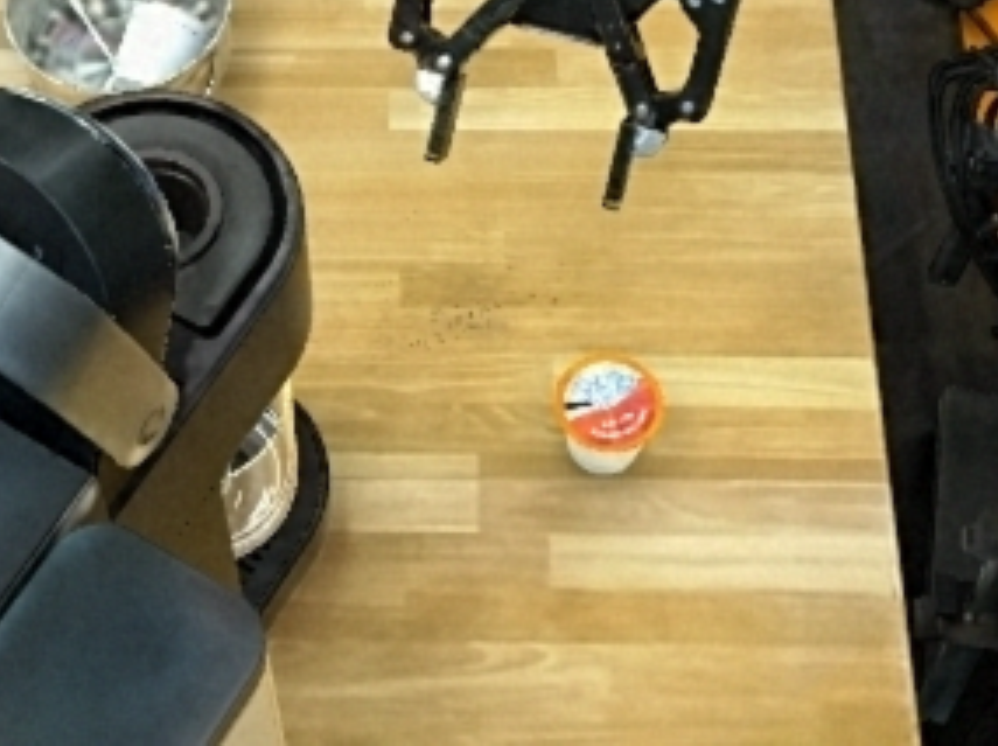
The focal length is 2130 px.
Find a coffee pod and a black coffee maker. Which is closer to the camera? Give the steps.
Coffee pod: at (614, 425), depth ~ 99.3 cm
Black coffee maker: at (159, 323), depth ~ 70.8 cm
Comparison: 70.8 < 99.3
Answer: black coffee maker
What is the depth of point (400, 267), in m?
1.09
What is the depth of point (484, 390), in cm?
105.4
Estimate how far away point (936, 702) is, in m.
1.13
